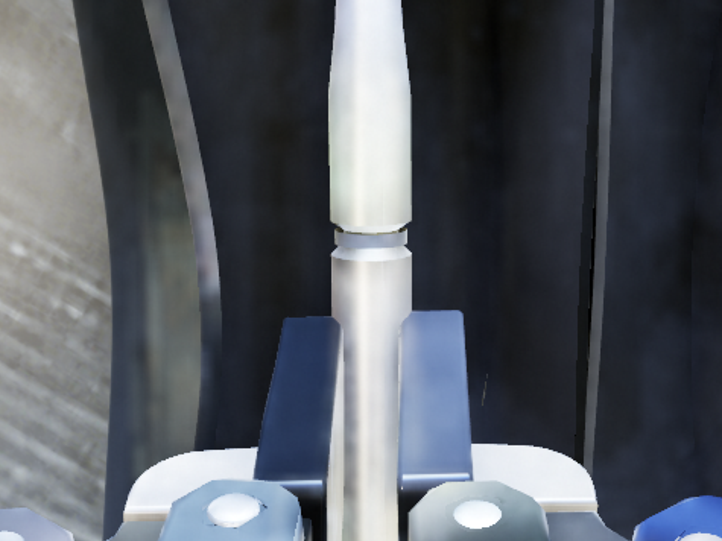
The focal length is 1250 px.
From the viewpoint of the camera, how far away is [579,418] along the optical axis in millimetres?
178

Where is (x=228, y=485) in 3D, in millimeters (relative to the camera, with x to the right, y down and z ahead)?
(-12, 19, 111)

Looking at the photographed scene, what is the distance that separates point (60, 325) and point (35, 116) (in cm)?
3.2

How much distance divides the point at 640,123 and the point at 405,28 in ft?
0.114

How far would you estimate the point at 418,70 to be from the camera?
173mm

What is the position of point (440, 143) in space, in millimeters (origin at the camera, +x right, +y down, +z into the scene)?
(11, -18, 179)

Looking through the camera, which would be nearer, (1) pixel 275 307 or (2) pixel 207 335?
(2) pixel 207 335

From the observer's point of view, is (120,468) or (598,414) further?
(598,414)

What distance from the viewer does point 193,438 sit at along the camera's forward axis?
0.452ft

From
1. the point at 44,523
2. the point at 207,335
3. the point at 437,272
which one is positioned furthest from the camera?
the point at 437,272

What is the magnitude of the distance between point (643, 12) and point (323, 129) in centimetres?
4.6

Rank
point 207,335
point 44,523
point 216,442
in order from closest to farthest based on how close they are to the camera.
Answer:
point 44,523
point 207,335
point 216,442

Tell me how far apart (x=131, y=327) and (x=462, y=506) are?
5.4 centimetres

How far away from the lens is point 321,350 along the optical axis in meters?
0.139

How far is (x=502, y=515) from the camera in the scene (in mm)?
106

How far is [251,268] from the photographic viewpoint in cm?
16.2

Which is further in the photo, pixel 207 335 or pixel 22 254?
pixel 22 254

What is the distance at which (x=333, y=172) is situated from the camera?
14.3 centimetres

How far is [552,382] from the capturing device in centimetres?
18.0

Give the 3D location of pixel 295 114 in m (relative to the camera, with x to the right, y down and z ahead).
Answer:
(-0.008, -0.020, 0.162)

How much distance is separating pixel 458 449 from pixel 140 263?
45 mm

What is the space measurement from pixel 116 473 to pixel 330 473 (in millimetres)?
39

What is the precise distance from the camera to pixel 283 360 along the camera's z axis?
137 millimetres
